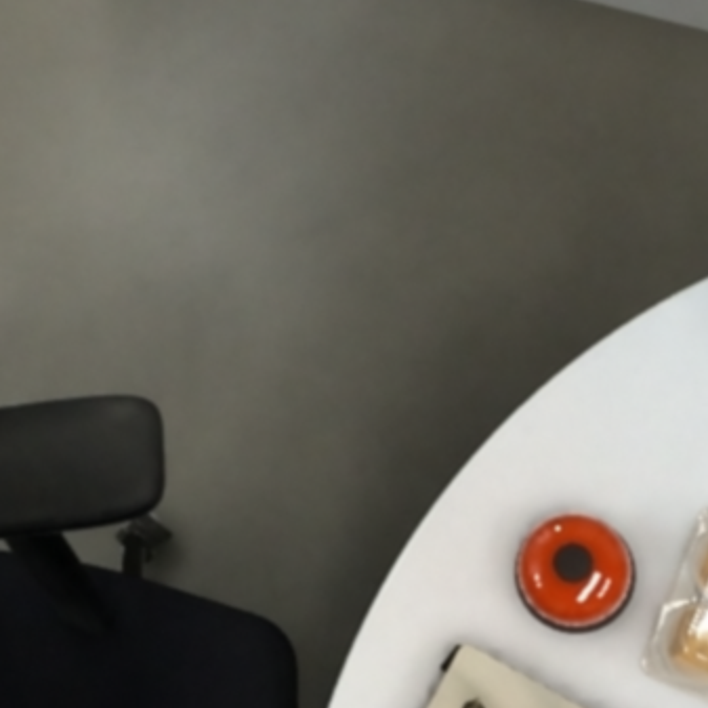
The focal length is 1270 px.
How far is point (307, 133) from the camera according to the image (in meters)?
1.729

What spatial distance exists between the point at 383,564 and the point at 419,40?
2.341ft

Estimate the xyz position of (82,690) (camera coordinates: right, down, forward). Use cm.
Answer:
(-23.0, 28.6, 107.0)

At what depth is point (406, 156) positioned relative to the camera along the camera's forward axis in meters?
1.690

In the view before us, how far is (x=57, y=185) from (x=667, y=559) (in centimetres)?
123.7

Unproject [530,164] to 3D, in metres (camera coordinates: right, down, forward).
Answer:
(0.229, -0.244, 1.653)

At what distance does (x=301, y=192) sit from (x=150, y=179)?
0.711ft

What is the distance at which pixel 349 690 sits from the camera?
76.6 cm

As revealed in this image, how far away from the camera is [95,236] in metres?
1.741

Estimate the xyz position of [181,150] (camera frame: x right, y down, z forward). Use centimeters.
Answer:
(-23.7, -28.0, 175.7)

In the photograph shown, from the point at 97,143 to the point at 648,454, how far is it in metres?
1.197

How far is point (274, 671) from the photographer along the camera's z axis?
1050 mm

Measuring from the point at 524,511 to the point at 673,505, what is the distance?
0.089 meters

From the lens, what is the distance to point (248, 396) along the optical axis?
1626 mm

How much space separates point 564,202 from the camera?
1628 mm

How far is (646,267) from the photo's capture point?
1.581 metres

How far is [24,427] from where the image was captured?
907 millimetres
